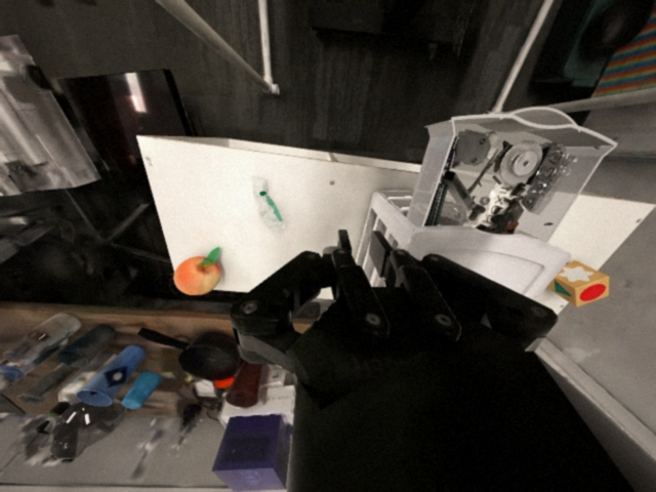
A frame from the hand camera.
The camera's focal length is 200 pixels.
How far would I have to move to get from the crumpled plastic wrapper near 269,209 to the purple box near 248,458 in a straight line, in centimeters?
Around 62.5 centimeters, point to point.
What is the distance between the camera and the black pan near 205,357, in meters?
Roughly 0.666 meters from the viewpoint.
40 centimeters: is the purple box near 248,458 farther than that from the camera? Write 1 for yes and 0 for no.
1
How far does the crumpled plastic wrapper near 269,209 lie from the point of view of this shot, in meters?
It's 0.341 meters away.
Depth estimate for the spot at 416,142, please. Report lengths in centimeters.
The depth is 107.1 centimeters.
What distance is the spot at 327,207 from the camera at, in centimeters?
About 36.3 centimeters.
